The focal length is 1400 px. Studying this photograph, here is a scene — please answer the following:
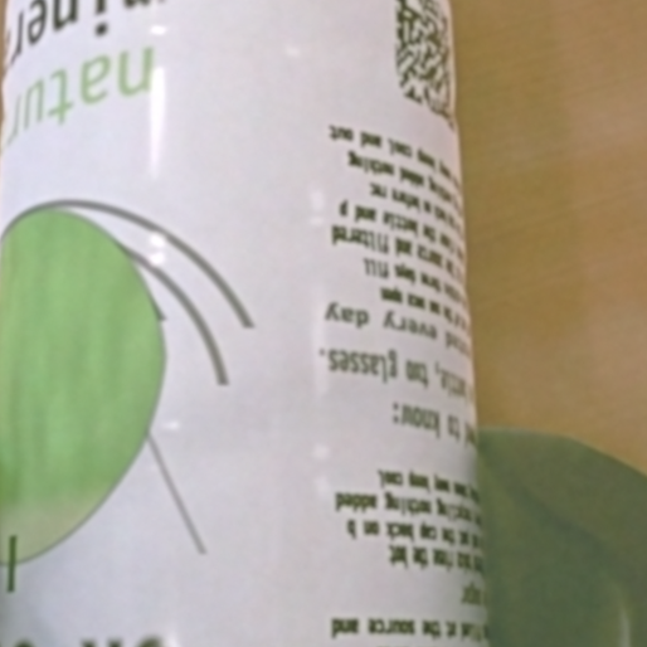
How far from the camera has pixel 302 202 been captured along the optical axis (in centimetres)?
15.5

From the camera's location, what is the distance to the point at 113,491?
0.15m

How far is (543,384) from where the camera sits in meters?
0.23

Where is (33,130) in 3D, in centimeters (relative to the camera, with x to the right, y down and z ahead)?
(-3.5, -2.3, 16.5)

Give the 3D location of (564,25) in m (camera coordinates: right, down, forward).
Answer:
(0.043, -0.053, 0.249)

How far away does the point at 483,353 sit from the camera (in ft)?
0.77

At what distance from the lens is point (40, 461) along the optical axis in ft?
0.50

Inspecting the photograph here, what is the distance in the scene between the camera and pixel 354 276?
15.5 cm

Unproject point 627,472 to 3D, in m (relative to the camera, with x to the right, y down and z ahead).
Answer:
(0.033, 0.016, 0.159)

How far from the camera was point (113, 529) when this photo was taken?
0.15 metres

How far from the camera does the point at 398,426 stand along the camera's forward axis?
0.15 m

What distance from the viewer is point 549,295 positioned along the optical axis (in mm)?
239
